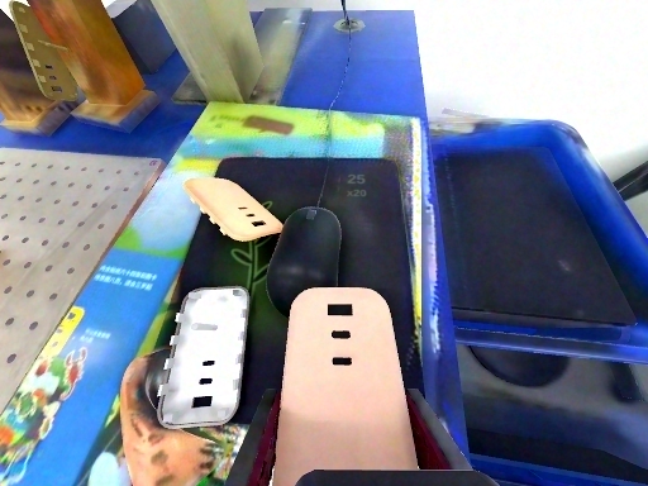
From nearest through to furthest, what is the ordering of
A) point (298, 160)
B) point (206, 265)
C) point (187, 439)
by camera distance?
point (187, 439), point (206, 265), point (298, 160)

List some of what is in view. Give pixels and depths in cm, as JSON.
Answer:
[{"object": "colourful printed board", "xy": [106, 337], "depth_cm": 15.8}, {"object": "white cover", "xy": [210, 332], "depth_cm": 15.3}, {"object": "peach cover", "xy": [344, 428], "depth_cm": 7.5}, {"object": "black mouse", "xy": [309, 258], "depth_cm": 13.9}]

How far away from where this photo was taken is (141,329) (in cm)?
15.9

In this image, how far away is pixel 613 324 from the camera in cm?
27.4

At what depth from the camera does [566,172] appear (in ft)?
1.27

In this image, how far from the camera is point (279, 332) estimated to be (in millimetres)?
152

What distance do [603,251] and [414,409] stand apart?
19.36 inches

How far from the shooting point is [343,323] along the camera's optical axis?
0.10 metres

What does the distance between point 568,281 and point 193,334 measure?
1.612 ft

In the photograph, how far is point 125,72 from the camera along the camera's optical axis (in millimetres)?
276

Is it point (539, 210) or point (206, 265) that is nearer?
point (206, 265)

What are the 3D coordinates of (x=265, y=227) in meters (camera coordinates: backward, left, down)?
(-0.167, 0.050, -0.013)

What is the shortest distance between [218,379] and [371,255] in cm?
14.9

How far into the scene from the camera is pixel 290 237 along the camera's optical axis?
150 mm

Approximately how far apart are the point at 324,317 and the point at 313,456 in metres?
0.05

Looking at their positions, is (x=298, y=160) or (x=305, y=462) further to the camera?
(x=298, y=160)

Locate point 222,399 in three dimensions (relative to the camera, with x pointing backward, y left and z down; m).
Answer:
(-0.135, 0.069, 0.106)

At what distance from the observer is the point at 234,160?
0.23m
